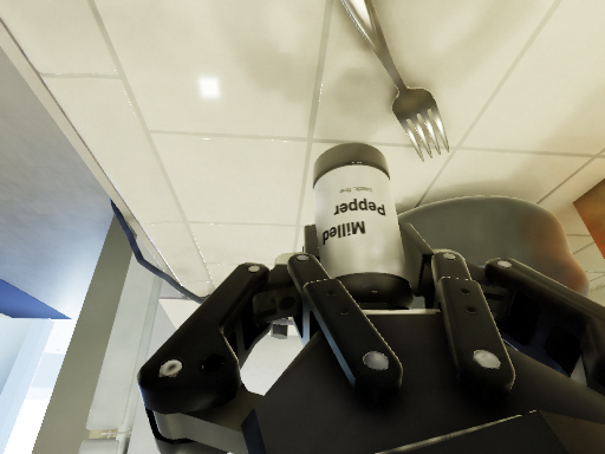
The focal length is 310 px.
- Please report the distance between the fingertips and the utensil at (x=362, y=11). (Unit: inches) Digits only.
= 4
